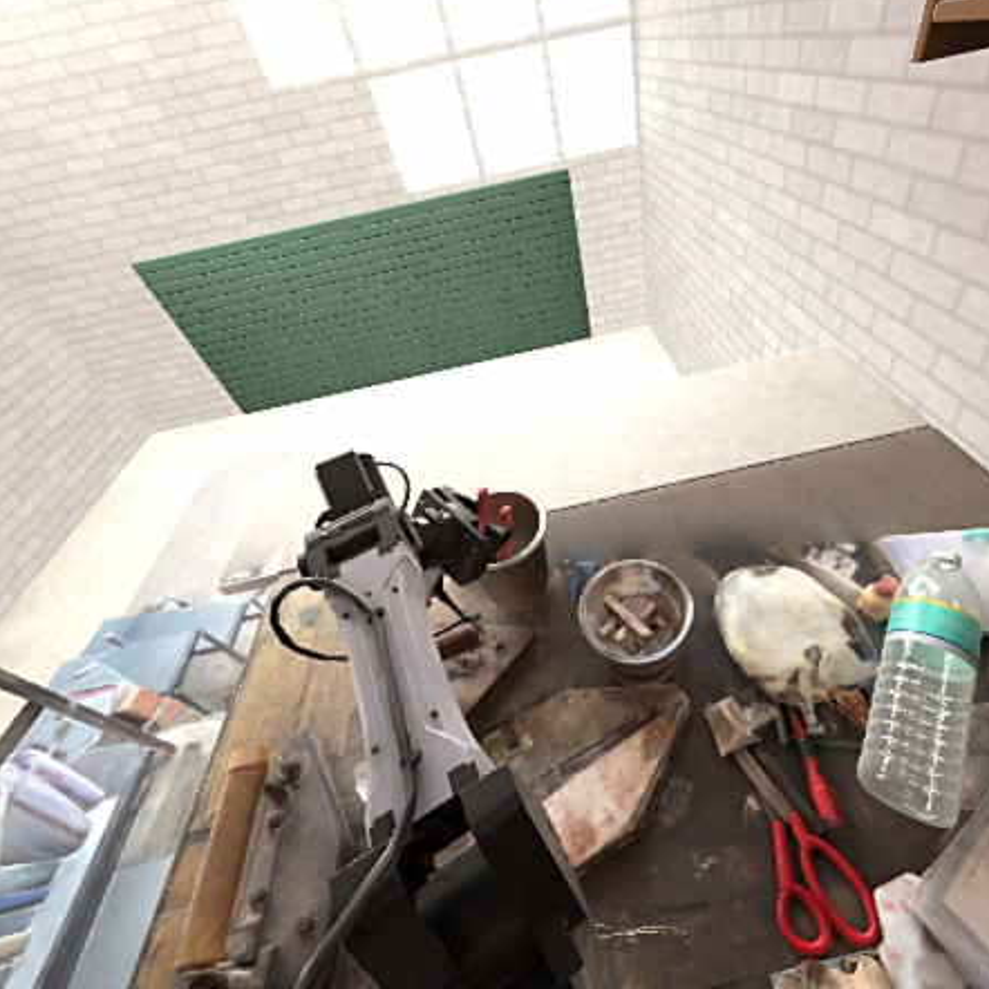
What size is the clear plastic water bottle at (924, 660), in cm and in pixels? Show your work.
Actual size: about 26.7 cm
Edges: (905, 814), (937, 557)
Size in pixels = sqrt((937 - 905)^2 + (814 - 557)^2) = 259 px
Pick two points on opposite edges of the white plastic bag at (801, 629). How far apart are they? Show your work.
Actual size: about 14.0 cm
Edges: (759, 686), (829, 592)
Size in pixels = sqrt((829 - 759)^2 + (686 - 592)^2) = 117 px
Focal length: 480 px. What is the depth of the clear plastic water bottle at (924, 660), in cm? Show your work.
Depth = focal length * actual size / size in pixels = 480 * 26.7 / 259 = 49.5 cm
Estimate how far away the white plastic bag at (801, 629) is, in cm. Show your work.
Depth = focal length * actual size / size in pixels = 480 * 14.0 / 117 = 57.4 cm
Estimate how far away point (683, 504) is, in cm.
82.4
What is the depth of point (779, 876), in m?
0.46
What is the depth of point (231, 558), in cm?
90.0
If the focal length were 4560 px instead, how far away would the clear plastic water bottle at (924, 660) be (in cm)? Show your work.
Depth = focal length * actual size / size in pixels = 4560 * 26.7 / 259 = 470.1 cm
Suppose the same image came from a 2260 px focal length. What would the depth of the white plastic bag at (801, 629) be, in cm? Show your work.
Depth = focal length * actual size / size in pixels = 2260 * 14.0 / 117 = 270.4 cm
